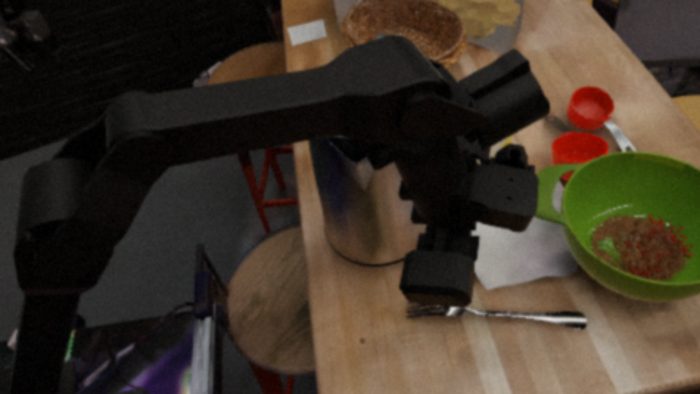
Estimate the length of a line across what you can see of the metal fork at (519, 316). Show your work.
True size ≈ 20.3 cm
Opposite edges: (406, 311), (586, 320)
Size in the image = sqrt((586 - 406)^2 + (320 - 311)^2) = 180 px
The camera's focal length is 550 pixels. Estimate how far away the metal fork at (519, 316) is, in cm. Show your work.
Depth = focal length * true size / size in the image = 550 * 20.3 / 180 = 62.0 cm
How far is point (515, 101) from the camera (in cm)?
42.8
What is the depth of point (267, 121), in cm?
35.8
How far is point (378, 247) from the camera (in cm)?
68.6
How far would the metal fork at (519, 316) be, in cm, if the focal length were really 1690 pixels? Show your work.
Depth = focal length * true size / size in the image = 1690 * 20.3 / 180 = 190.6 cm
